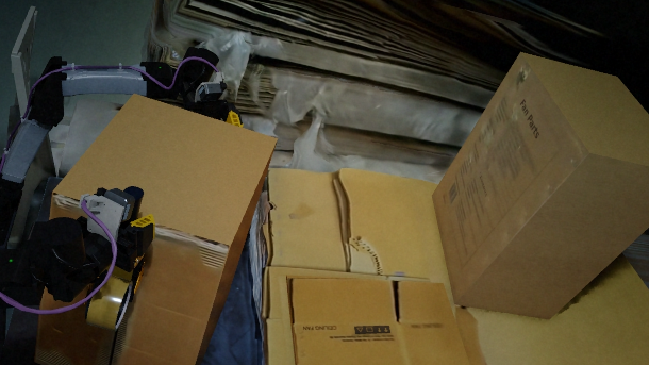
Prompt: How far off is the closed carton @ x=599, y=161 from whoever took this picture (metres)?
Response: About 1.39 m

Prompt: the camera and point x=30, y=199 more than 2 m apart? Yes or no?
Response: Yes

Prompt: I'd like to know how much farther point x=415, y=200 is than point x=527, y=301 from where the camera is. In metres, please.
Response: About 0.28 m

